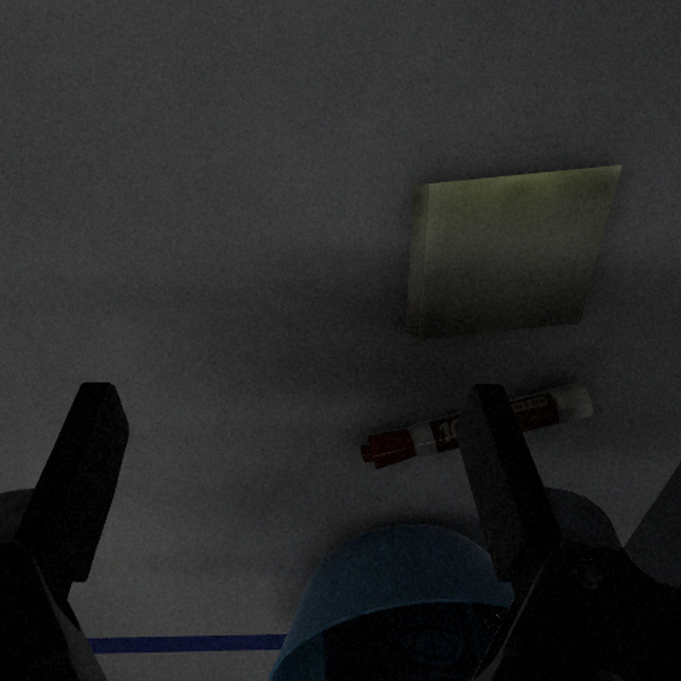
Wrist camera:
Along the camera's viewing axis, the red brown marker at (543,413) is 11 inches out.
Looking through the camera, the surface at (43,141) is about 7 inches away.
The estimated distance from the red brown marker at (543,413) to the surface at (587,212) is 4 inches.
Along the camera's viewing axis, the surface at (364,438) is 12 inches out.
